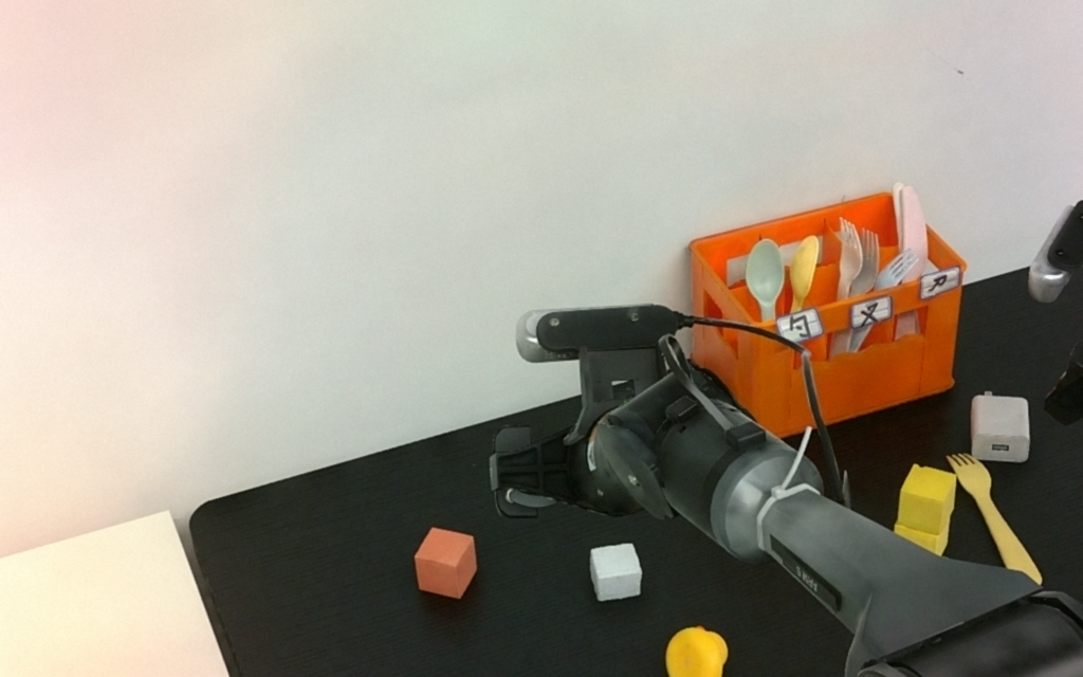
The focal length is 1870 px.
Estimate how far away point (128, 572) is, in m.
1.452
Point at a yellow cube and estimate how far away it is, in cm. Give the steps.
Pixel: (932, 511)
Opposite edges: (919, 529), (935, 468)
Apparent size = √((935 − 919)² + (529 − 468)²) = 63 px
Physical size ≈ 4.8 cm
Distance = focal length × physical size / apparent size = 1870 × 4.8 / 63 = 142.5 cm
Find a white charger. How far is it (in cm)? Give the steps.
Pixel: (991, 438)
Opposite edges: (970, 426), (1029, 426)
Apparent size = 1029 − 970 = 59 px
Physical size ≈ 4.6 cm
Distance = focal length × physical size / apparent size = 1870 × 4.6 / 59 = 145.8 cm
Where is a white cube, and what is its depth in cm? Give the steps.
Pixel: (621, 569)
Opposite edges: (612, 545), (619, 598)
Apparent size = √((619 − 612)² + (598 − 545)²) = 53 px
Physical size ≈ 4.0 cm
Distance = focal length × physical size / apparent size = 1870 × 4.0 / 53 = 141.1 cm
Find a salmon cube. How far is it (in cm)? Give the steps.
Pixel: (457, 562)
Opposite edges: (438, 593), (452, 532)
Apparent size = √((452 − 438)² + (593 − 532)²) = 63 px
Physical size ≈ 4.7 cm
Distance = focal length × physical size / apparent size = 1870 × 4.7 / 63 = 139.5 cm
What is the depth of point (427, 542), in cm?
142.4
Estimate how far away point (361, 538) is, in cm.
148.1
